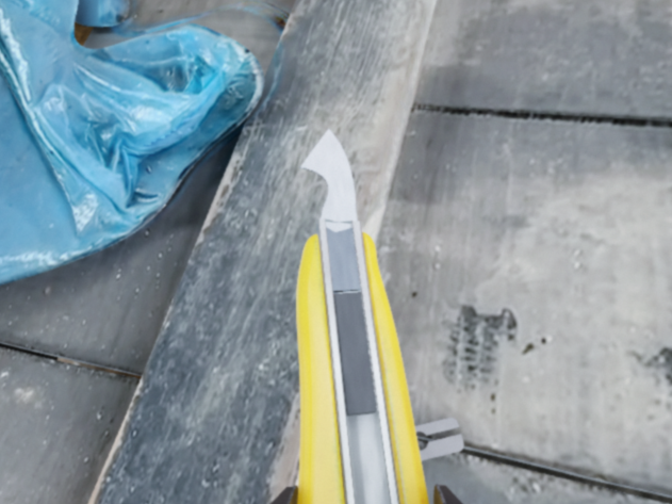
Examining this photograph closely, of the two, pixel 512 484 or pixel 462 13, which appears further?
pixel 462 13

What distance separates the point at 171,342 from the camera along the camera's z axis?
0.186m

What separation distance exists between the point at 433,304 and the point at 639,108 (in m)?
0.124

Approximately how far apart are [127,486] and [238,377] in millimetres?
49

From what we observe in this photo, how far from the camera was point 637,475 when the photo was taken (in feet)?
0.479

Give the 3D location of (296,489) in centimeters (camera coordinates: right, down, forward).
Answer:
(-0.6, 4.0, 8.3)

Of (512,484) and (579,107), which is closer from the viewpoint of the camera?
(512,484)

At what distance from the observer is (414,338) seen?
0.181 m

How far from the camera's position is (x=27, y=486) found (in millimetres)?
196

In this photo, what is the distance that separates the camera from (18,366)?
0.719 ft

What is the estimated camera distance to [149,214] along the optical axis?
22.3 cm

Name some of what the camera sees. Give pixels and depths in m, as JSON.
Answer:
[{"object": "yellow utility knife", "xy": [342, 417], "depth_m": 0.086}, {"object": "small grey metal plate", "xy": [456, 446], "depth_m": 0.161}]

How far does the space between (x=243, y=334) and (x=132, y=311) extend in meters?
0.065

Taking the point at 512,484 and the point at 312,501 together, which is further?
the point at 512,484

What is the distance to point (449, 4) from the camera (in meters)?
0.246

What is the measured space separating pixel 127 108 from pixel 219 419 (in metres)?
0.152

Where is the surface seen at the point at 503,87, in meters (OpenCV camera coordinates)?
(0.078, -0.077, 0.217)

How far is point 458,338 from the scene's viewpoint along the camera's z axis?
0.579ft
